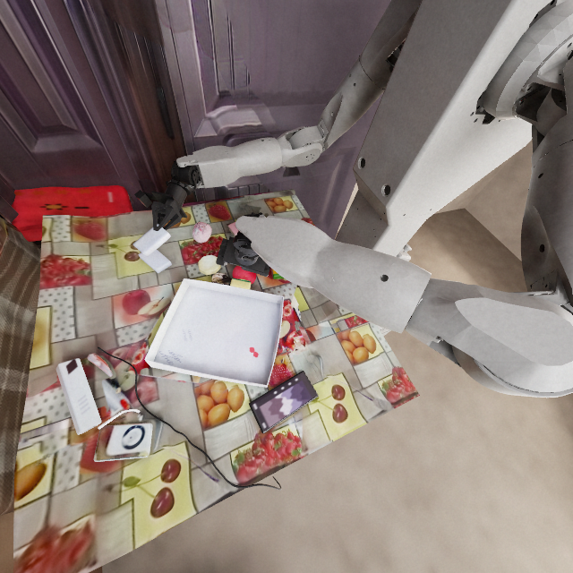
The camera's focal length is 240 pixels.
In terms of distance to the camera, which is greater: the black smartphone @ [267, 414] or the white block @ [159, 238]? Tell me briefly.
The white block is further.
Report the depth value at the white power bank @ [75, 389]. (Unit: mm) Tell me briefly.
I'd estimate 516 mm.
Could you estimate how far the white box lid tray @ [198, 309] is from the camera? (Unit: mm) Tell me briefly.
Estimated at 701 mm.
Which is closer: pixel [140, 4], pixel [177, 490]? Tell me briefly.
Pixel [177, 490], by the look of it.
Is pixel [558, 329] further back in the scene than pixel [289, 213]?
No
How far away from the viewer does pixel [186, 372] sit? (Unit: mm) Tell me briefly.
585 mm, roughly.
distance from camera to pixel [59, 253]? (Unit: mm) Tell me briefly.
Estimated at 705 mm.
Next, the distance between the white block @ [159, 238] and the black smartphone @ [267, 414]. (Unit: mm) Tell me briefly.
Looks like 548 mm.
